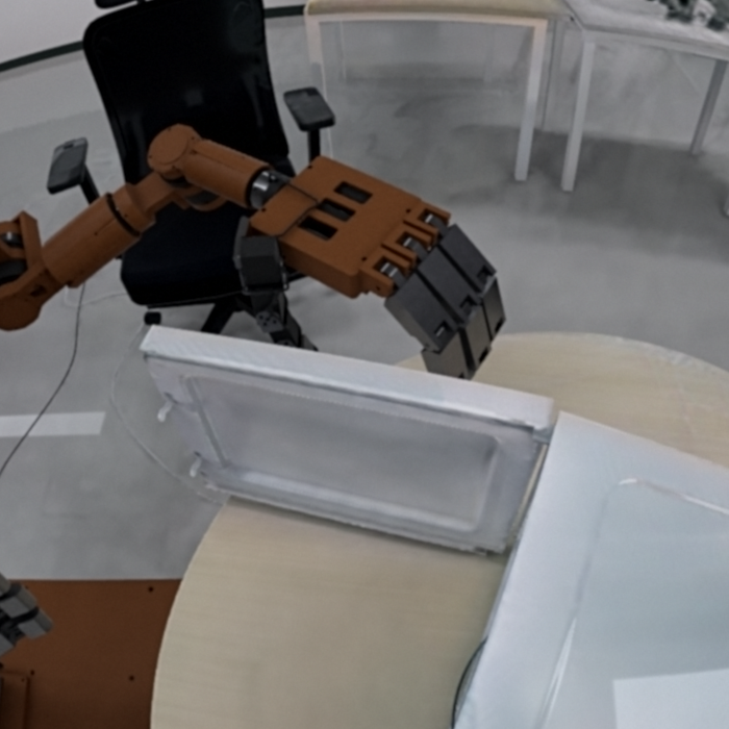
Q: What's the depth of the spot at pixel 170,605 in this frame?
A: It's about 104.3 cm away.
Q: Depth of the white microwave oven seen at 694,677 from the viewer?
A: Looks like 31.8 cm.
Q: What distance separates the spot at pixel 170,605 from the white microwave oven seen at 694,677?
A: Approximately 95.8 cm.
Q: What's the depth to the spot at pixel 126,659?
A: Close to 97.5 cm.
Q: Tell me how far it is between the spot at pixel 638,631 and the spot at pixel 267,438.
A: Close to 38.5 cm.
Q: Between the spot at pixel 267,438 and the spot at pixel 638,631, which is further from where the shot was taken?
A: Farther: the spot at pixel 267,438
Q: Is the spot at pixel 244,387 at a shallower depth than the spot at pixel 153,609? True or false?
A: True
Q: In this image, is the spot at pixel 463,434 over 100 cm away from the camera? True or false?
A: False
